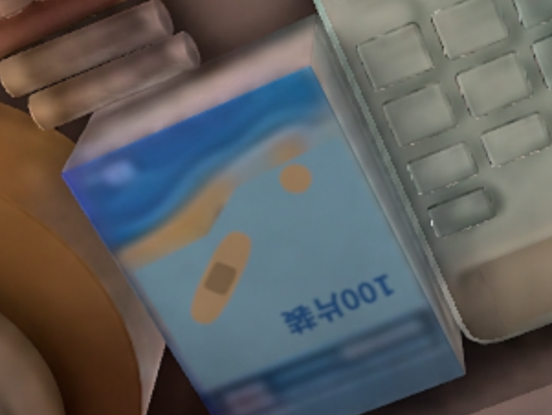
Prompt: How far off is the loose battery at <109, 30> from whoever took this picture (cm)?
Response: It's roughly 34.1 cm from the lens.

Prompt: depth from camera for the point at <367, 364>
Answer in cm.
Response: Depth: 34.2 cm.

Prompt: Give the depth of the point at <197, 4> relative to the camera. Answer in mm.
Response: 346 mm, roughly.

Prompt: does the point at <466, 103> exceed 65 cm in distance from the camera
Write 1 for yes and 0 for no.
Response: 0

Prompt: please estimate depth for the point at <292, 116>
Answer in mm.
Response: It's roughly 311 mm from the lens.

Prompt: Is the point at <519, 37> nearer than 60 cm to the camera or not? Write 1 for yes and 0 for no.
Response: 1

